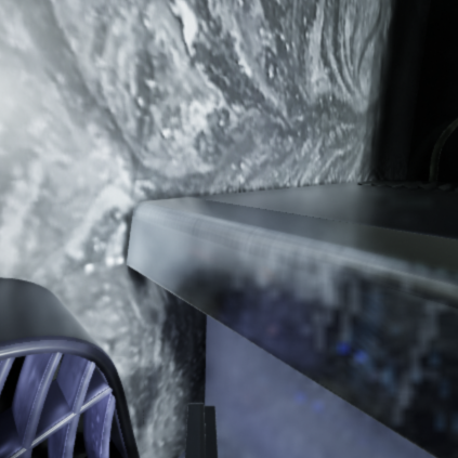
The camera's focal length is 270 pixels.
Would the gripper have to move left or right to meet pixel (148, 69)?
Left, as far as I can tell.
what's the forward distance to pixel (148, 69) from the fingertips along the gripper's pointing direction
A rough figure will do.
1 centimetre forward.
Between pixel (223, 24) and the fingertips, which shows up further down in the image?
The fingertips are further down in the image.
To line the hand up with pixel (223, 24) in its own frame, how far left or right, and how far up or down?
It's 0.5 inches right and 7.4 inches up.
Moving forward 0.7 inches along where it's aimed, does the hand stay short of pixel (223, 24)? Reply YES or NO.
YES
